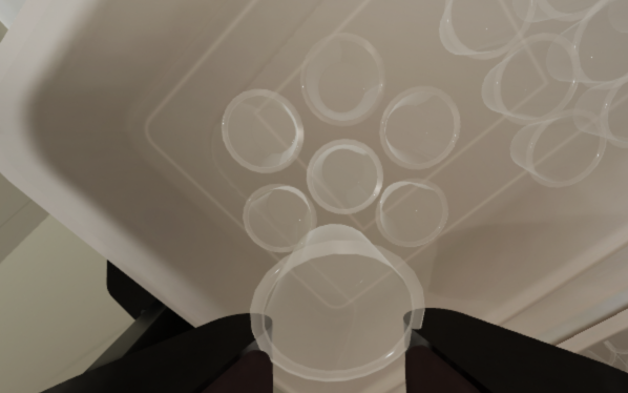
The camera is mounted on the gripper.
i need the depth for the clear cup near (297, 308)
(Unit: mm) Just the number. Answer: 84
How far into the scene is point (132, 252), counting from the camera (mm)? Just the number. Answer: 138
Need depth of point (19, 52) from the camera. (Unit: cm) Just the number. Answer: 11.0
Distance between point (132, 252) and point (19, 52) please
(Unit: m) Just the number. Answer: 0.093
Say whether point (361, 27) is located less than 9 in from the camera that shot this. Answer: Yes.
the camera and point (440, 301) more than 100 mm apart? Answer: Yes.
